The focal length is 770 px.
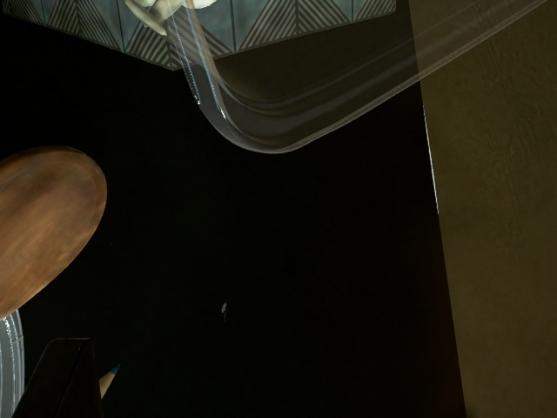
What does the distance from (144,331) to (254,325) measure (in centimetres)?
8.9

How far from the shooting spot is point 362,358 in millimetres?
612

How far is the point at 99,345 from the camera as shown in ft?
1.412

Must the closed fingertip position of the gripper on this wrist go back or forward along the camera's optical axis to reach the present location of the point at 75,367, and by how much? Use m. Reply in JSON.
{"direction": "back", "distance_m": 0.024}

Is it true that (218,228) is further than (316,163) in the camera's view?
No

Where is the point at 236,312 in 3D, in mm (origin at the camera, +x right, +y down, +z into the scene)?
(-27, 67, 496)

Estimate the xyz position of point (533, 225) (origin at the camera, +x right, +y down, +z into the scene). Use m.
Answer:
(0.182, 0.012, 0.544)

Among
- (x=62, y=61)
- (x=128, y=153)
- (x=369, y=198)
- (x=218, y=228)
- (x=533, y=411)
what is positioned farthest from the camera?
(x=533, y=411)

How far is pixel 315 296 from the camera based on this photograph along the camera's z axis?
54.6 cm

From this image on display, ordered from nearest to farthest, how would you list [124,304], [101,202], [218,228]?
[101,202] → [124,304] → [218,228]

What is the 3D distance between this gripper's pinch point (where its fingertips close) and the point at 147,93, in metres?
0.280

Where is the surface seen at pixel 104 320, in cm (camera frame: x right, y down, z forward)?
(-9.7, 6.1, 42.7)

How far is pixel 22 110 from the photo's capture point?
356 mm

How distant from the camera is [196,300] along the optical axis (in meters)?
0.469

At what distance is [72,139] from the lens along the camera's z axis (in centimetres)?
37.8

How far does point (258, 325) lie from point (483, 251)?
201 mm

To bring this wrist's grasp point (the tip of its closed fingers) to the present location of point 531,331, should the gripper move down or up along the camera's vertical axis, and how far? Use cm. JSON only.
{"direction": "down", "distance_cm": 7.4}

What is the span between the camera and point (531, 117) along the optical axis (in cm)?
48.9

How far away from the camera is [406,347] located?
0.652 m

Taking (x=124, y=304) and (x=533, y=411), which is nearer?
(x=124, y=304)

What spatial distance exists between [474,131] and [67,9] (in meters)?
0.327

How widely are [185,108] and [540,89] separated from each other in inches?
8.66

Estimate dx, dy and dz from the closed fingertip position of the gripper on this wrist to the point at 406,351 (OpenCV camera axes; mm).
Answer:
(97, 97, 511)

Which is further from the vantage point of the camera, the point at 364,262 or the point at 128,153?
the point at 364,262

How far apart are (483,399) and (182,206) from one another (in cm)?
42.7

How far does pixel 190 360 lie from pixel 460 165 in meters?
0.244

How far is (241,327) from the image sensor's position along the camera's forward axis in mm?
504
